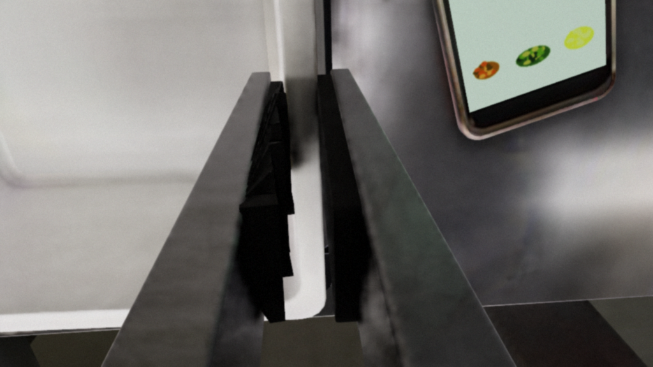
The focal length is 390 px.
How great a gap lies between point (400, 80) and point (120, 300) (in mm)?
152

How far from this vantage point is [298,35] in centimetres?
7.2

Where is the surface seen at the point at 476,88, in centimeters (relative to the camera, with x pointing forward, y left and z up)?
(18.7, -7.2, 4.6)

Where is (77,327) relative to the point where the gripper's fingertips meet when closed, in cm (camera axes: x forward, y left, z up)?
(1.7, 6.0, -5.2)

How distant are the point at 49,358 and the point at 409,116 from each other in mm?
1776

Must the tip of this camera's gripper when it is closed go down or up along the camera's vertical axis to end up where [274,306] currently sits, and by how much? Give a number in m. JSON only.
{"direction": "down", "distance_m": 0.030}

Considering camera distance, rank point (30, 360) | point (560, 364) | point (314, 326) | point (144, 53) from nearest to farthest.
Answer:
1. point (144, 53)
2. point (30, 360)
3. point (560, 364)
4. point (314, 326)

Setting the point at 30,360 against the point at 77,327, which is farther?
the point at 30,360

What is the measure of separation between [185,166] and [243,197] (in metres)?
0.122

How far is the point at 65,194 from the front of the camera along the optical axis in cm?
14.8

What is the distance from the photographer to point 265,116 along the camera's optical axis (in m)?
0.062

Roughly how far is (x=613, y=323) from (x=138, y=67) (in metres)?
1.937

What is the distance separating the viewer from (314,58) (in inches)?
2.93

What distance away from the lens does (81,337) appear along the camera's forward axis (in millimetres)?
1408

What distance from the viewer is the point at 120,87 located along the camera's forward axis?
0.461ft

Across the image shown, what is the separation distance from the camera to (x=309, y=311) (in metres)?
0.103

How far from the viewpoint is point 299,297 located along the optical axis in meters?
0.101

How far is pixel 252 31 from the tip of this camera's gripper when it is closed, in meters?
0.064

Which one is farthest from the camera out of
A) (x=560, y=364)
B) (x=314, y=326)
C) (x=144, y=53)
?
(x=314, y=326)

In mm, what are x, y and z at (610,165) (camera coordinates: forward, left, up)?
(223, -162, 10)

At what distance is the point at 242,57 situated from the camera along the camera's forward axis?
137mm

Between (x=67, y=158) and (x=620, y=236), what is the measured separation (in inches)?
12.04

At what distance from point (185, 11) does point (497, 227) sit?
0.670 ft

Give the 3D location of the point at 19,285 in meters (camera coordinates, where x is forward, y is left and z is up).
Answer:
(0.109, 0.086, -0.029)

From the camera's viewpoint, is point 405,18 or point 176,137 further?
point 405,18

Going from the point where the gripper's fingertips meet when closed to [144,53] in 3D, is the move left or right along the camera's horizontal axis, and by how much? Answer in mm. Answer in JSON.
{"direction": "left", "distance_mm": 58}

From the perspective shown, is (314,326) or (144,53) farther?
(314,326)
